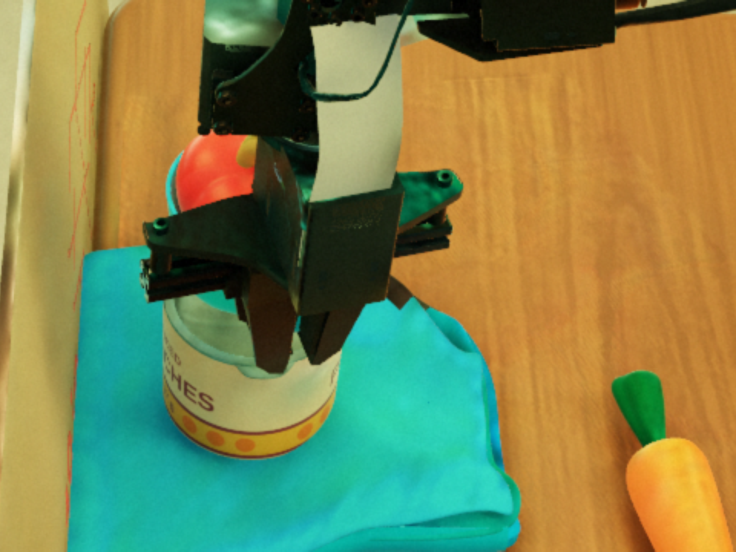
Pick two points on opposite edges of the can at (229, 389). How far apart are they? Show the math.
Actual size: about 6.0 cm
Endpoints: (162, 372), (327, 414)
Size in the image = sqrt((327 - 162)^2 + (414 - 372)^2) = 170 px
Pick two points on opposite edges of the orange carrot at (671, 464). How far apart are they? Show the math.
Actual size: about 2.8 cm
Endpoints: (627, 479), (703, 454)
Size in the image = sqrt((703 - 627)^2 + (479 - 454)^2) = 80 px
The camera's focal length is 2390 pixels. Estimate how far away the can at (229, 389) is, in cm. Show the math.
Depth = focal length * actual size / size in the image = 2390 * 6.0 / 170 = 84.4 cm
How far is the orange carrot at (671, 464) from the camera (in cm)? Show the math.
Depth = focal length * actual size / size in the image = 2390 * 2.8 / 80 = 83.7 cm
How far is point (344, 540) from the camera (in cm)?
81.7
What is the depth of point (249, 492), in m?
0.827
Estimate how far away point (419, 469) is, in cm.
82.8
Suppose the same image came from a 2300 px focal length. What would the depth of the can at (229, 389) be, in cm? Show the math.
Depth = focal length * actual size / size in the image = 2300 * 6.0 / 170 = 81.2 cm
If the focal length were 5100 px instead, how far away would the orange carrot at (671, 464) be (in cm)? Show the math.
Depth = focal length * actual size / size in the image = 5100 * 2.8 / 80 = 178.5 cm
